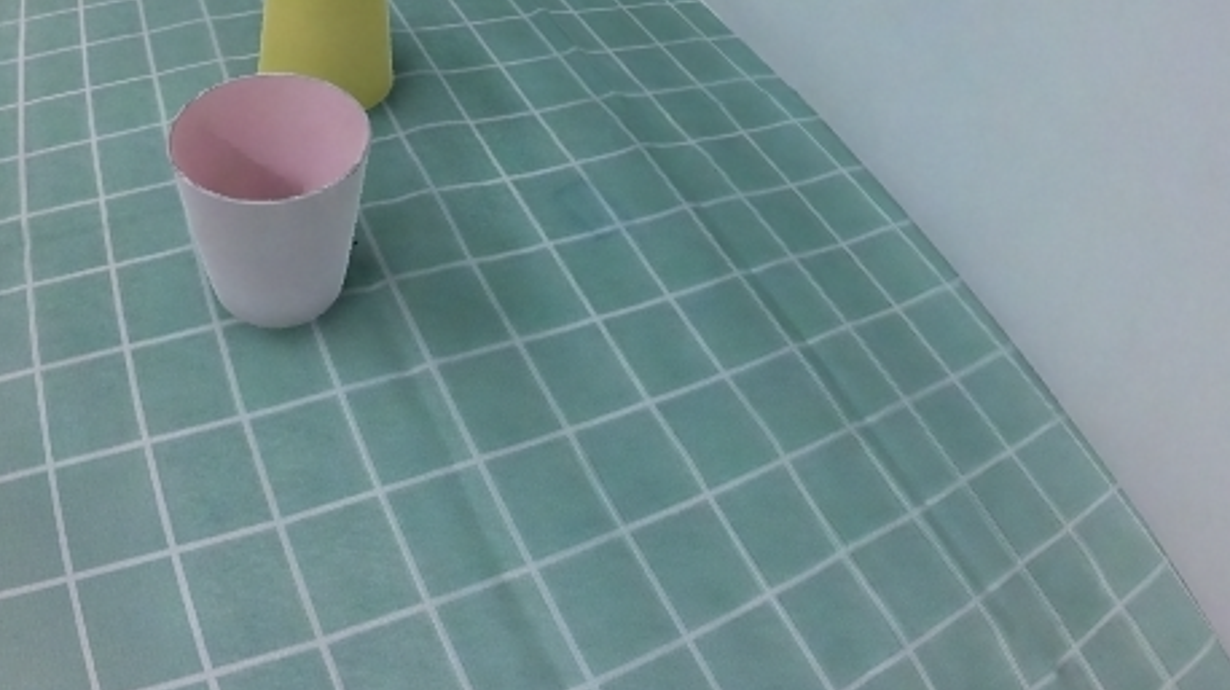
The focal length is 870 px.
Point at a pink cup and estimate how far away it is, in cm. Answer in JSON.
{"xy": [280, 159], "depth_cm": 35.3}
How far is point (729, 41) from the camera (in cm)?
56.2
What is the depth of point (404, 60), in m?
0.483
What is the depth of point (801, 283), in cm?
40.9
